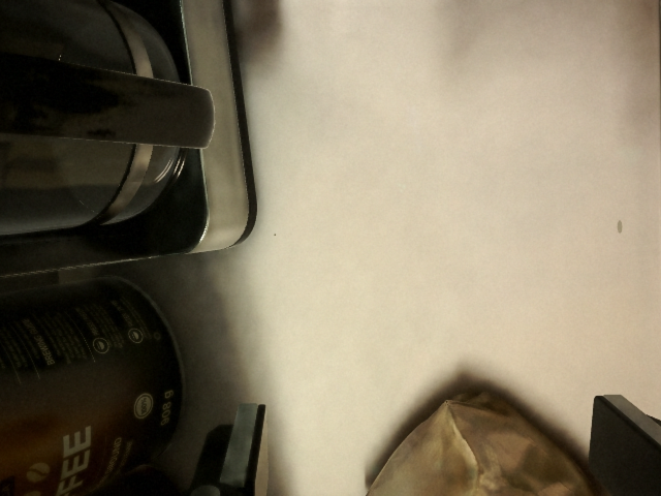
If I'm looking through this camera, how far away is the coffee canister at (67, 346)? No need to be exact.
38 cm.
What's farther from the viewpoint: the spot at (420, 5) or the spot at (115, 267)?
The spot at (115, 267).
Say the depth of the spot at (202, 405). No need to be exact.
44 cm.
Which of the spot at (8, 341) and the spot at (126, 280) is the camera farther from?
The spot at (126, 280).
